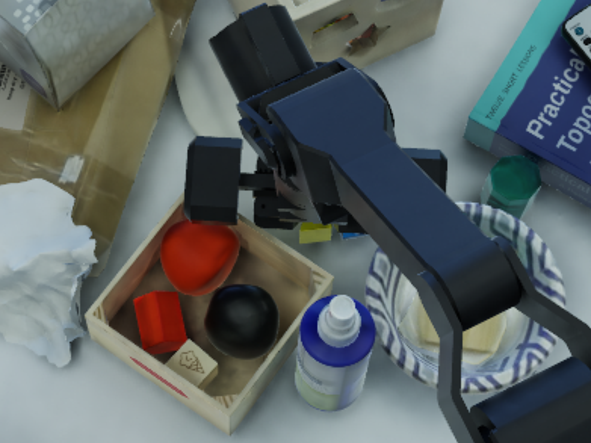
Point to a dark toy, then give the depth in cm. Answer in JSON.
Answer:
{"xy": [232, 312], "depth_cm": 116.8}

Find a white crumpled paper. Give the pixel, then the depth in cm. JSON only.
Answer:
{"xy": [23, 254], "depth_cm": 116.6}

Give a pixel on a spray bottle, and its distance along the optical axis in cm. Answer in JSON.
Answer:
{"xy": [330, 378], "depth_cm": 110.2}

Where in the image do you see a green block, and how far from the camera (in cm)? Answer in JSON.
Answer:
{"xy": [514, 174], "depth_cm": 120.8}

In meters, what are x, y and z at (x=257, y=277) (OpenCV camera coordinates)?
(-0.029, 0.043, 1.226)

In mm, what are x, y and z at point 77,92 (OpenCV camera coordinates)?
(-168, -99, 1220)

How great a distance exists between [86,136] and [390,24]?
254 mm

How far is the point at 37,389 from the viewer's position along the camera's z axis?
1.194 meters

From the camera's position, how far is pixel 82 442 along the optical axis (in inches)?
46.51

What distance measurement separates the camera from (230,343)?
1.176 metres

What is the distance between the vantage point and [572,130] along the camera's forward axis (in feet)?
4.045

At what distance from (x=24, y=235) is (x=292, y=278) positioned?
0.207 metres

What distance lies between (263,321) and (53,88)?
234 millimetres

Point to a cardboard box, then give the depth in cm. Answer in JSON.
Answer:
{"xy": [99, 151], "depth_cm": 120.3}

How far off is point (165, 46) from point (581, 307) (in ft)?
1.263

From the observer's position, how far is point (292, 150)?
3.105 feet

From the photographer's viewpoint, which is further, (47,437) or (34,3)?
(47,437)

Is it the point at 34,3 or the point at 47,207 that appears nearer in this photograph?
the point at 34,3

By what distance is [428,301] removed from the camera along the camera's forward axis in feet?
2.721

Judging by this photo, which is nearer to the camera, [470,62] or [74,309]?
[74,309]

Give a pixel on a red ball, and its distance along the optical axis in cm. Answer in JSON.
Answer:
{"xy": [203, 269], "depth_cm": 117.9}

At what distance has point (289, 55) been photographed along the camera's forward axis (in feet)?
3.335

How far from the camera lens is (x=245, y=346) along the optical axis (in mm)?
1174
